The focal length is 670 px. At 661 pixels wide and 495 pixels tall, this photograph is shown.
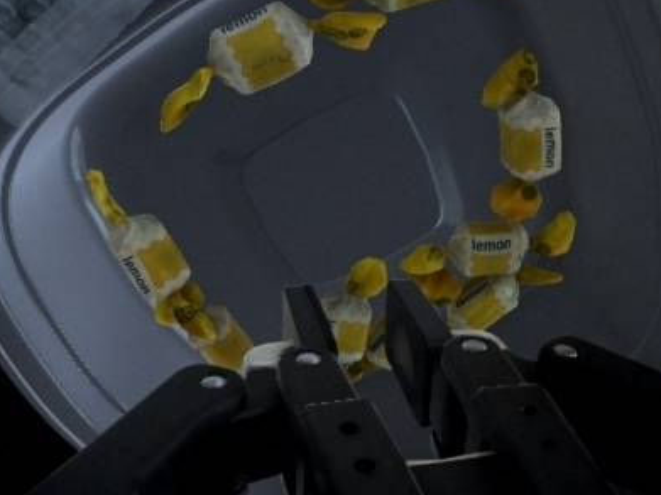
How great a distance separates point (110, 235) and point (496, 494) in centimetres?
12.8

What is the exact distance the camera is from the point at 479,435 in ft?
0.356

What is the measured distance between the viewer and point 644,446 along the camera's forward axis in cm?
11.3

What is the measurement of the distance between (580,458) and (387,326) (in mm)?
87

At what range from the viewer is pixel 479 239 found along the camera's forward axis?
0.634 feet

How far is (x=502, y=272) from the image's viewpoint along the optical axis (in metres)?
0.201

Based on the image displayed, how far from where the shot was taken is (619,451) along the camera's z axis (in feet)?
0.414

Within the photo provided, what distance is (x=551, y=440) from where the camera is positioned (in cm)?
9.5

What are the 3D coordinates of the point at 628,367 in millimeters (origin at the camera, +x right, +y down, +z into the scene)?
(58, 23, 122)

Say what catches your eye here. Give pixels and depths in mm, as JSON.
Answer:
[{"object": "sweet", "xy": [482, 242], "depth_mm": 194}]

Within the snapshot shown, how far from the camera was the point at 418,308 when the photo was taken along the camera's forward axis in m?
0.155

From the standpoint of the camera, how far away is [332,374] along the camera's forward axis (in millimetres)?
120

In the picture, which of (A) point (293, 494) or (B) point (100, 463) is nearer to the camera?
(B) point (100, 463)

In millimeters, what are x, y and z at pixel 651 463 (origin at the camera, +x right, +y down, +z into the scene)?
(65, 42, 120)

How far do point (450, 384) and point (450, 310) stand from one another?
79 millimetres

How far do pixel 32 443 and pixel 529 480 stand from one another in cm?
20.1
